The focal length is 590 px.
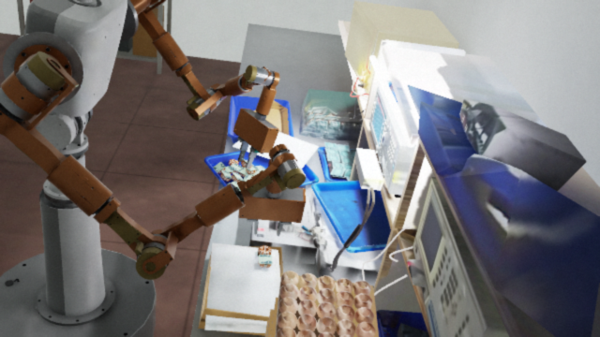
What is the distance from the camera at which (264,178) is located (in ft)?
4.180

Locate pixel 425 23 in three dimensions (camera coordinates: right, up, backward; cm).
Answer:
(45.1, 52.2, -211.9)

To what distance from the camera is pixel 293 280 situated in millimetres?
1080

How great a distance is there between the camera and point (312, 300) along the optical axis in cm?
105.3

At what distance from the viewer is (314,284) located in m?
1.084

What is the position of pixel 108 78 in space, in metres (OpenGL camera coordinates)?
(-0.529, 0.250, -1.622)

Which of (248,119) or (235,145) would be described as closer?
(248,119)

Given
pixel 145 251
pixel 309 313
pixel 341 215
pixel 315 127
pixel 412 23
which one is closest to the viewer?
pixel 309 313

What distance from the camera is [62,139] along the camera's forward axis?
5.172 feet

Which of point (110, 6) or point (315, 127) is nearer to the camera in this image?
point (110, 6)

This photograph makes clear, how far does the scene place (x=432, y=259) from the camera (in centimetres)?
112.5

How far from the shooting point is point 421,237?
122.0 cm

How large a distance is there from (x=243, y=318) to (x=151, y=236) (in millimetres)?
301

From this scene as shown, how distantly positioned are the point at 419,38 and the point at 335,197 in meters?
0.599

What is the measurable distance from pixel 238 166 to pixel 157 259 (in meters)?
0.864

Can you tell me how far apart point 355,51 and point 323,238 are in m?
0.855

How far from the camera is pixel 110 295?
1.987 meters
